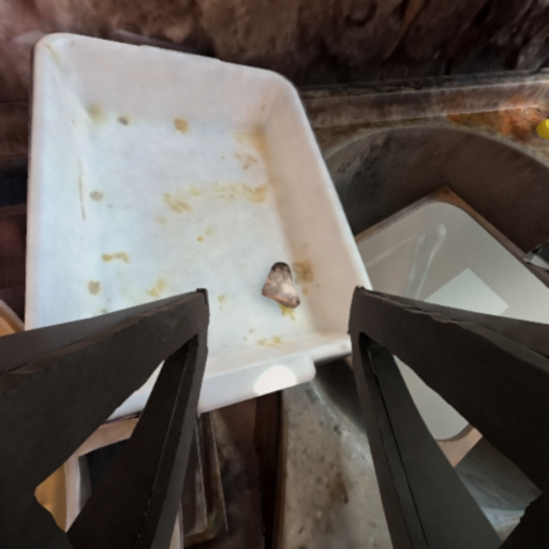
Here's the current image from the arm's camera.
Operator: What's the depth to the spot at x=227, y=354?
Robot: Approx. 9.1 inches.
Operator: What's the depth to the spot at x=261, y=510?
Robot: Approx. 10.0 inches.
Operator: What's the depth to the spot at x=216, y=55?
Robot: Approx. 12.0 inches.
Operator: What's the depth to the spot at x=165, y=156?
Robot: Approx. 11.7 inches.
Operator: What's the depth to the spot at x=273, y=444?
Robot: Approx. 10.0 inches.
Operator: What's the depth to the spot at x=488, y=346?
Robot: Approx. 1.2 inches.
